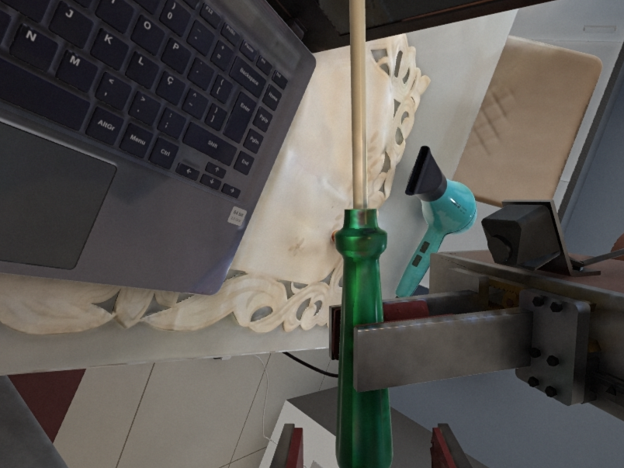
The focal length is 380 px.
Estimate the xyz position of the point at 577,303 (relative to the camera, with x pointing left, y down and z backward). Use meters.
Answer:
(-0.095, 0.025, -0.126)

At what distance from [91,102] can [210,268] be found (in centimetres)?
14.9

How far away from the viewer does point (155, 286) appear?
29.0cm

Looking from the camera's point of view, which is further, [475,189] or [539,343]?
[475,189]

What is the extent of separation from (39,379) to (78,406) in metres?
0.515

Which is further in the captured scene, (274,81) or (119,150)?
(274,81)

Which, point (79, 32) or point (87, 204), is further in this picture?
point (87, 204)

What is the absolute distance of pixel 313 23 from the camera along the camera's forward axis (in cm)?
30.4

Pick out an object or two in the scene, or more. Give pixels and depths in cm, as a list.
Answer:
- green handled screwdriver (361, 263): 13.4 cm
- teal hair dryer (426, 181): 50.5 cm

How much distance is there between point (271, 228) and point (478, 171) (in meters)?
0.693

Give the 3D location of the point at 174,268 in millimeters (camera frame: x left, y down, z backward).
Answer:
(103, 27, -297)

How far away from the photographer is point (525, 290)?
0.476 ft

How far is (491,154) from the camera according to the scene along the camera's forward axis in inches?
35.33

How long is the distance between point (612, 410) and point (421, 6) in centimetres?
26.5

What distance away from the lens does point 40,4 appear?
193mm

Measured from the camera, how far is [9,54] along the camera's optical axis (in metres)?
0.192

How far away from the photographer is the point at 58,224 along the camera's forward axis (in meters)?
0.230

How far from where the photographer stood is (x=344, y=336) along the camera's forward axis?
13.9cm
